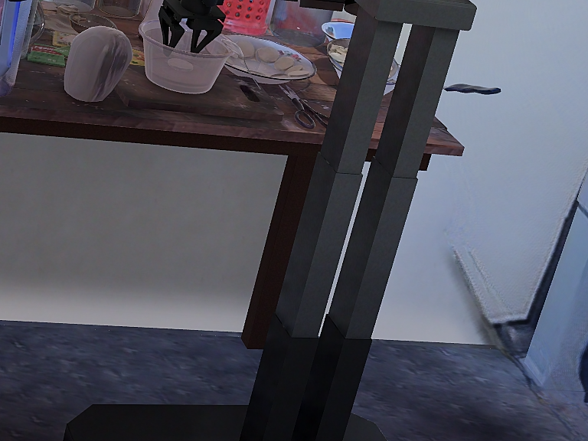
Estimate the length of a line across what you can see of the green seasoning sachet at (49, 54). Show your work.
Actual size ≈ 6.0 cm
Opposite edges: (31, 51), (64, 57)
Size in pixels = sqrt((64 - 31)^2 + (57 - 51)^2) = 34 px
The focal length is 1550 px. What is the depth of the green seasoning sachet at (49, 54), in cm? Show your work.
Depth = focal length * actual size / size in pixels = 1550 * 6.0 / 34 = 273.5 cm
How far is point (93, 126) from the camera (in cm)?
274.0
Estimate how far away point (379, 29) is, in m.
2.214
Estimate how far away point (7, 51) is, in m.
2.492
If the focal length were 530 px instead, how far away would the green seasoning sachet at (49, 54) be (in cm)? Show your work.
Depth = focal length * actual size / size in pixels = 530 * 6.0 / 34 = 93.5 cm
